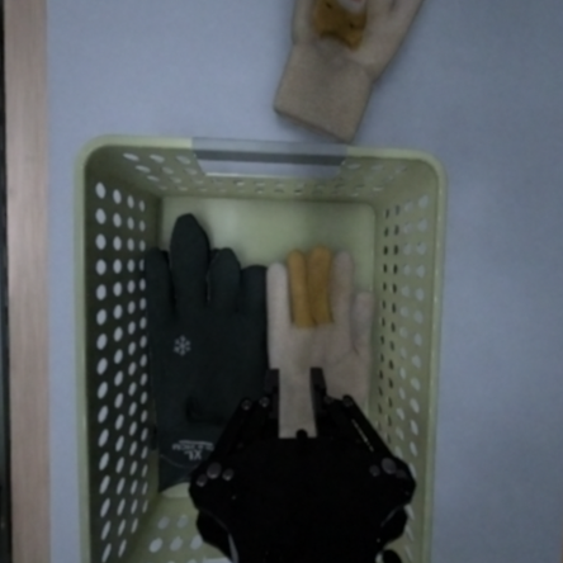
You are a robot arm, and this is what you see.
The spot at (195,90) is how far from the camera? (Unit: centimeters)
I'd estimate 20.8 cm.
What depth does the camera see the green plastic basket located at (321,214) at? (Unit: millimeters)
The green plastic basket located at (321,214) sits about 223 mm away.
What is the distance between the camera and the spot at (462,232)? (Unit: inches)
About 9.2 in from the camera.
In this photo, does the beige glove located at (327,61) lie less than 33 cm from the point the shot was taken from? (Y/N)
Y
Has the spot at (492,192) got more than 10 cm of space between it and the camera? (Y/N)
Y
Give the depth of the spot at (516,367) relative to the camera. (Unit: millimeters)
252 mm from the camera.
